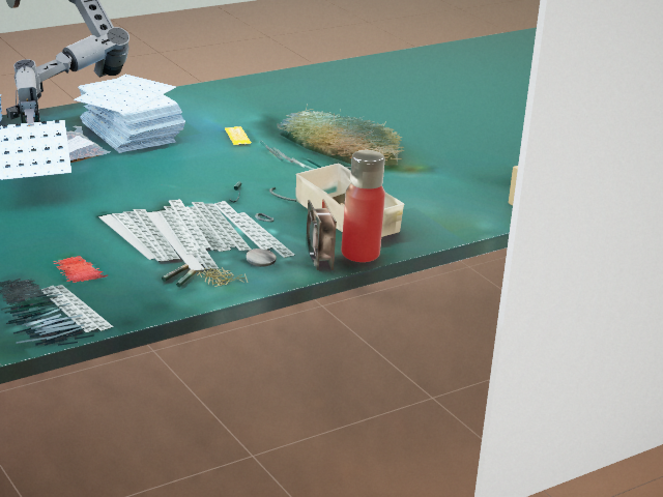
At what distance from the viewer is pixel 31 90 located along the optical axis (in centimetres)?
340.6

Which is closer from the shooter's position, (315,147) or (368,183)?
(368,183)

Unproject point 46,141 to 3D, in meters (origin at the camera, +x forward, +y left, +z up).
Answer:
(3.333, 0.701, 0.263)

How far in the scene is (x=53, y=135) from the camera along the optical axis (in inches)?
132.14

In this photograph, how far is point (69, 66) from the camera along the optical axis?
3690mm

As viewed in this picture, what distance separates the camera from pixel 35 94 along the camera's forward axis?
342.1 centimetres

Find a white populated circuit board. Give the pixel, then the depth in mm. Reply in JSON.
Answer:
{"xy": [35, 147], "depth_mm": 3310}

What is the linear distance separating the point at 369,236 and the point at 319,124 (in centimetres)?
66.9

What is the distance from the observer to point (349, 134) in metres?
3.59

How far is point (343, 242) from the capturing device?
309.2cm

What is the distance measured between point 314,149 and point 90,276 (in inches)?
35.39

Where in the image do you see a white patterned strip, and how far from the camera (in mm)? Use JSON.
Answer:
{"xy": [284, 250], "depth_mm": 3117}

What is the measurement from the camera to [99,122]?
3646mm

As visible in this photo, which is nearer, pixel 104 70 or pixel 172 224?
pixel 172 224

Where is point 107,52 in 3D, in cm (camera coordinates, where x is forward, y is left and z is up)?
(377.8, 62.4, 54.6)

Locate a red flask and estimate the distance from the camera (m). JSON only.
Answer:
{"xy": [356, 215], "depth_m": 3.036}

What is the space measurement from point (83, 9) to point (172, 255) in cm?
114.7

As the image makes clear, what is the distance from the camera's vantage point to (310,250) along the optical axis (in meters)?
3.11

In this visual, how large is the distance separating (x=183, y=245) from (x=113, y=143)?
59.7 centimetres

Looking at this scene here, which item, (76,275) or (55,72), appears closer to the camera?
(76,275)
